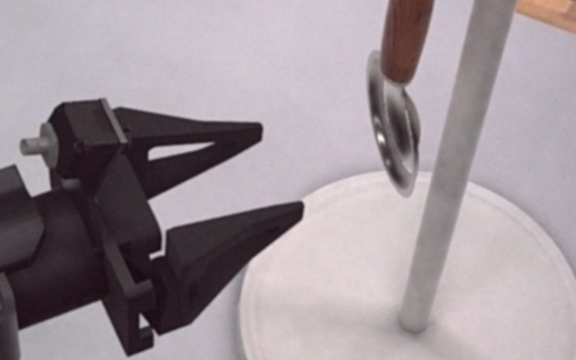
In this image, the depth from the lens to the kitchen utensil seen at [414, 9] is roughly 807 mm.
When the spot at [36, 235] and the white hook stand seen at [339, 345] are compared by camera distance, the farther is the white hook stand seen at [339, 345].
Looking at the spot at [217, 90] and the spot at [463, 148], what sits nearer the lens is the spot at [463, 148].
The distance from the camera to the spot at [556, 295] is 1132 mm.
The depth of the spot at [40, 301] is 842 mm.
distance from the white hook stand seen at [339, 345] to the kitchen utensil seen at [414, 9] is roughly 346 mm
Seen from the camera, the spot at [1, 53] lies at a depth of 1214 mm.
